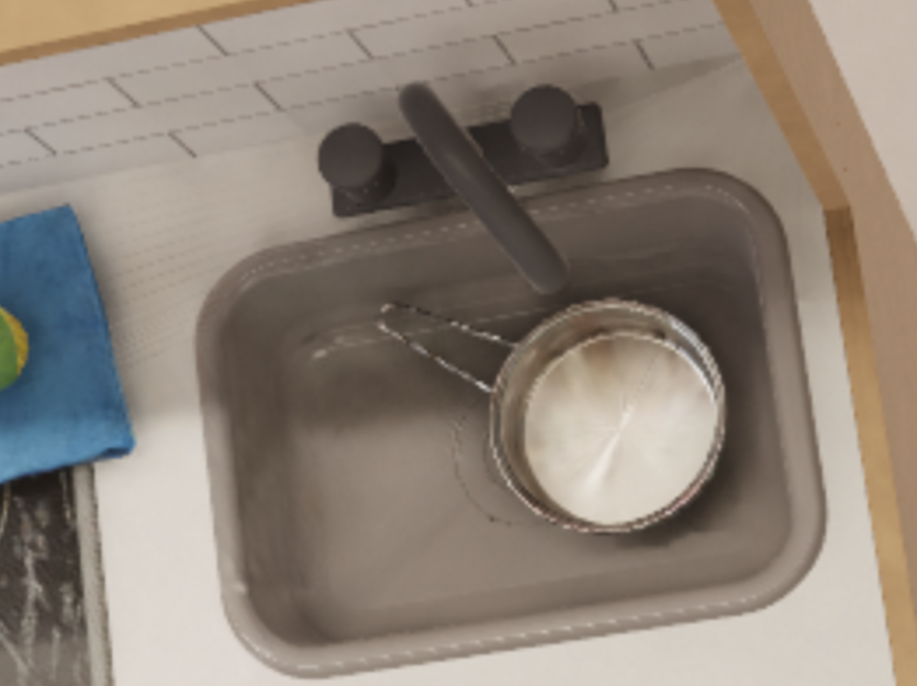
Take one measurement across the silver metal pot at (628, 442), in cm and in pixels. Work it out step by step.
Actual size ≈ 8.7 cm
Edges: (550, 315), (554, 524)
Apparent size = sqrt((554 - 550)^2 + (524 - 315)^2) = 209 px
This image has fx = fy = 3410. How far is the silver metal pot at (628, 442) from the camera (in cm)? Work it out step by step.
Distance = focal length * actual size / apparent size = 3410 * 8.7 / 209 = 141.9 cm
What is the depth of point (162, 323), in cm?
142.2
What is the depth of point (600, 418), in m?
1.411
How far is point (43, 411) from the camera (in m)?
1.418
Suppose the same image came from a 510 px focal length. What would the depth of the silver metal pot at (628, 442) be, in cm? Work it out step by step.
Distance = focal length * actual size / apparent size = 510 * 8.7 / 209 = 21.2 cm
